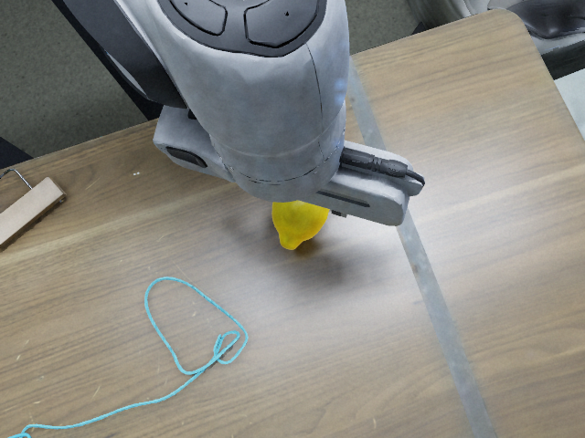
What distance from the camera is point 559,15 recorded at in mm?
1192

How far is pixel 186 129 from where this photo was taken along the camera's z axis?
1.089ft

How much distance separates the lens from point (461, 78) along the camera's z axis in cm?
57.6

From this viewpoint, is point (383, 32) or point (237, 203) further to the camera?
point (383, 32)

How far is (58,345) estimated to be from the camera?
53.3cm

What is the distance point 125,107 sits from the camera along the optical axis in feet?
5.213

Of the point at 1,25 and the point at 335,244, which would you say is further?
the point at 1,25

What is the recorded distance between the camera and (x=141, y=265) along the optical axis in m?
0.548

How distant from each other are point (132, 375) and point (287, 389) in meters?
0.165

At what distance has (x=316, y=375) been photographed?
0.504 meters

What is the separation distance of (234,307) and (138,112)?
1218 mm

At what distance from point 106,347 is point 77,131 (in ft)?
4.045

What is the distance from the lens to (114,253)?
21.84 inches

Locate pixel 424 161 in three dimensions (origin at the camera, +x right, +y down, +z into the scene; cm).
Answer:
(14.8, -6.4, 55.3)

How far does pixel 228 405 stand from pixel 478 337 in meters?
0.264

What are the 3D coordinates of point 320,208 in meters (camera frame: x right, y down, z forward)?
(0.028, -0.011, 0.498)

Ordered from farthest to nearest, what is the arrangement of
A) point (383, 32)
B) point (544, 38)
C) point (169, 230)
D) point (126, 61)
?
point (383, 32) > point (544, 38) > point (169, 230) > point (126, 61)

